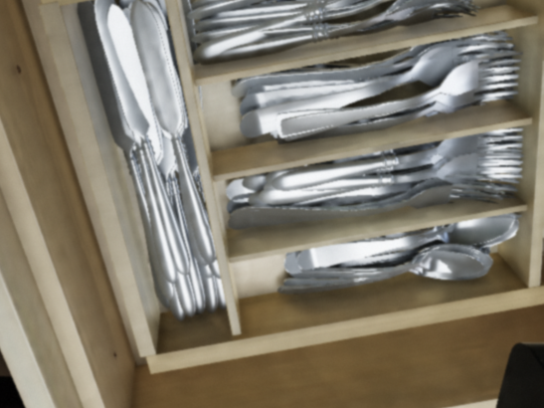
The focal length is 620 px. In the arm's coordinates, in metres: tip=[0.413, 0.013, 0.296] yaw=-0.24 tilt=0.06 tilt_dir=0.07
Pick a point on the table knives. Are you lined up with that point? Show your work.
Table knives: at (172, 244)
Spot straight below the gripper: (188, 16)
Error right in the picture ≈ -0.018 m
Error up in the picture ≈ -0.164 m
Picture right, in the arm's axes = (cos(yaw), sin(yaw)) = (cos(-0.24), sin(-0.24)) = (0.971, -0.238)
Picture up, in the arm's axes = (-sin(yaw), cos(yaw)) = (0.238, 0.971)
Move = error right · picture right + error up · picture up = -0.018 · (0.971, -0.238) + (-0.164) · (0.238, 0.971) = (-0.057, -0.155) m
New position = tip + move = (0.413, 0.013) + (-0.057, -0.155) = (0.356, -0.142) m
Distance to move = √((-0.057)² + (-0.155)²) = 0.165 m
Lined up (within 0.02 m)? 0.165 ≥ 0.02, so no
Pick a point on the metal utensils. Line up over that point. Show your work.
Metal utensils: at (468, 267)
Spot straight below the gripper: (188, 16)
Error right in the picture ≈ 0.215 m
Error up in the picture ≈ -0.186 m
Picture right, in the arm's axes = (cos(yaw), sin(yaw)) = (cos(-0.24), sin(-0.24)) = (0.971, -0.238)
Picture up, in the arm's axes = (-sin(yaw), cos(yaw)) = (0.238, 0.971)
Move = error right · picture right + error up · picture up = 0.215 · (0.971, -0.238) + (-0.186) · (0.238, 0.971) = (0.164, -0.232) m
New position = tip + move = (0.413, 0.013) + (0.164, -0.232) = (0.577, -0.219) m
Distance to move = √(0.164² + (-0.232)²) = 0.284 m
Lined up before moving (within 0.02 m)? 0.284 ≥ 0.02, so no
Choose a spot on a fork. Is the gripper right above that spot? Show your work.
Fork: at (458, 166)
Spot straight below the gripper: (188, 16)
Error right in the picture ≈ 0.196 m
Error up in the picture ≈ -0.103 m
Picture right, in the arm's axes = (cos(yaw), sin(yaw)) = (cos(-0.24), sin(-0.24)) = (0.971, -0.238)
Picture up, in the arm's axes = (-sin(yaw), cos(yaw)) = (0.238, 0.971)
Move = error right · picture right + error up · picture up = 0.196 · (0.971, -0.238) + (-0.103) · (0.238, 0.971) = (0.166, -0.147) m
New position = tip + move = (0.413, 0.013) + (0.166, -0.147) = (0.579, -0.134) m
Distance to move = √(0.166² + (-0.147)²) = 0.222 m
Lined up (within 0.02 m)? 0.222 ≥ 0.02, so no
